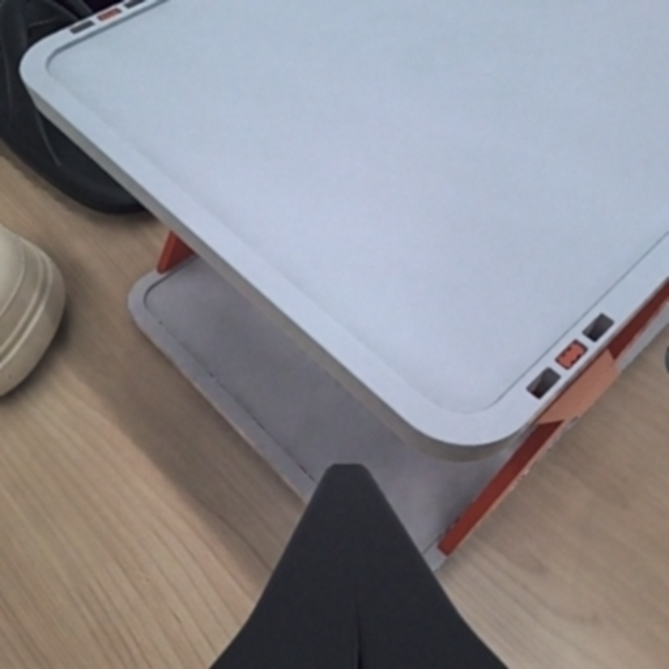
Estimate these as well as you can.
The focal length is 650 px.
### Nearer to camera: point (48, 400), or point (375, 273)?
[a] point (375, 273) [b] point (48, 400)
a

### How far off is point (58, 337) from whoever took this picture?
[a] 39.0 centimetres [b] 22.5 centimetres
a

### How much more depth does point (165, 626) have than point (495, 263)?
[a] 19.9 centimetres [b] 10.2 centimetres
b

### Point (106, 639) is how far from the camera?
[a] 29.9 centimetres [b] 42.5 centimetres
a

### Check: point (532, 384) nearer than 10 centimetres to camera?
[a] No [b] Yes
a

